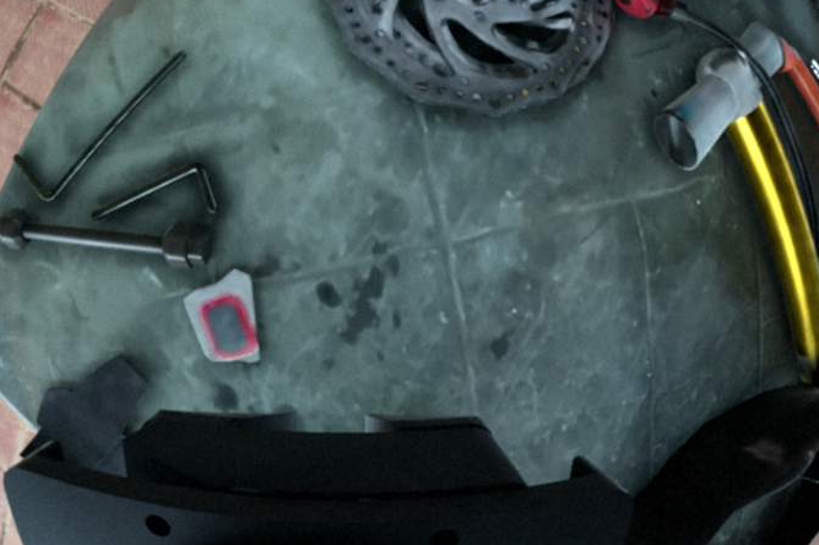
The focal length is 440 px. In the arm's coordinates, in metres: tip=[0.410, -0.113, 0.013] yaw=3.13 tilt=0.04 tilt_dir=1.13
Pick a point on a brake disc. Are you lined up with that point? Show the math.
Brake disc: at (444, 9)
Spot straight below the gripper: (338, 379)
Error right in the picture ≈ 0.053 m
Error up in the picture ≈ 0.185 m
Picture right, in the arm's axes = (cos(yaw), sin(yaw)) = (cos(3.13), sin(3.13)) = (-1.000, 0.012)
Picture up, in the arm's axes = (-sin(yaw), cos(yaw)) = (-0.012, -1.000)
Move = error right × picture right + error up × picture up = 0.053 × (-1.000, 0.012) + 0.185 × (-0.012, -1.000) = (-0.055, -0.184) m
New position = tip + move = (0.410, -0.113) + (-0.055, -0.184) = (0.355, -0.297) m
Length of the move = √((-0.055)² + (-0.184)²) = 0.192 m
Lined up (within 0.02 m)? 0.192 ≥ 0.02, so no
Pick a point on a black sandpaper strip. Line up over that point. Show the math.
Black sandpaper strip: at (104, 396)
Spot straight below the gripper: (338, 379)
Error right in the picture ≈ -0.125 m
Error up in the picture ≈ -0.016 m
Picture right, in the arm's axes = (cos(yaw), sin(yaw)) = (cos(3.13), sin(3.13)) = (-1.000, 0.012)
Picture up, in the arm's axes = (-sin(yaw), cos(yaw)) = (-0.012, -1.000)
Move = error right × picture right + error up × picture up = -0.125 × (-1.000, 0.012) + (-0.016) × (-0.012, -1.000) = (0.125, 0.015) m
New position = tip + move = (0.410, -0.113) + (0.125, 0.015) = (0.535, -0.098) m
Length of the move = √(0.125² + 0.015²) = 0.126 m
Already lined up (within 0.02 m)? 0.126 ≥ 0.02, so no
